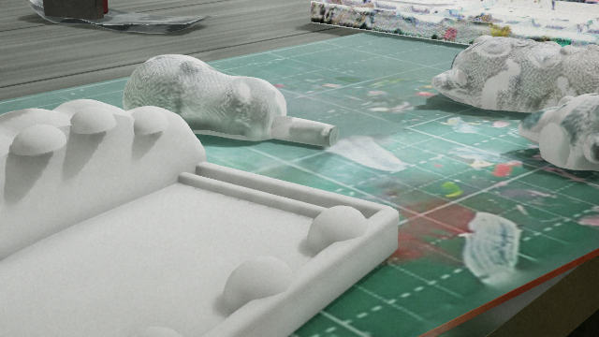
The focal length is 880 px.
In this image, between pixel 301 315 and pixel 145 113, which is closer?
pixel 301 315

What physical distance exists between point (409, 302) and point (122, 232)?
0.305 feet

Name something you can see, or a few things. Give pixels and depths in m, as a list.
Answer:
- white plaster figurine (245, 118): 0.393 m

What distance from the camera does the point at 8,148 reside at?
0.263 meters

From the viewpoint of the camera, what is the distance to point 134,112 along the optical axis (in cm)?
30.2

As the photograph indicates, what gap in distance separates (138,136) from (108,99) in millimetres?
176

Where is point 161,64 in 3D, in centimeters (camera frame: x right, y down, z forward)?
(-6.4, -4.9, 41.0)

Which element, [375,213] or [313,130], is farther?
[313,130]

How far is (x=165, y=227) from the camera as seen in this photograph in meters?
0.281

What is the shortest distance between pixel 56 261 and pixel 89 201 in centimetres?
3.2

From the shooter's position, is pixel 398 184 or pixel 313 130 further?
pixel 313 130

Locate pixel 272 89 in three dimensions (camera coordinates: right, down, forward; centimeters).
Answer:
(-1.2, -3.6, 40.0)

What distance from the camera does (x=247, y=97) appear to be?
1.290 ft

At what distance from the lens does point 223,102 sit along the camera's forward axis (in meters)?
0.396

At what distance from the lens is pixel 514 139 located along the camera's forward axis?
15.86 inches

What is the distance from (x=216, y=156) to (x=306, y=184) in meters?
0.051

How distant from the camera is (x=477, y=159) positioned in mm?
377

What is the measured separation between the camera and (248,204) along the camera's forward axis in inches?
11.70
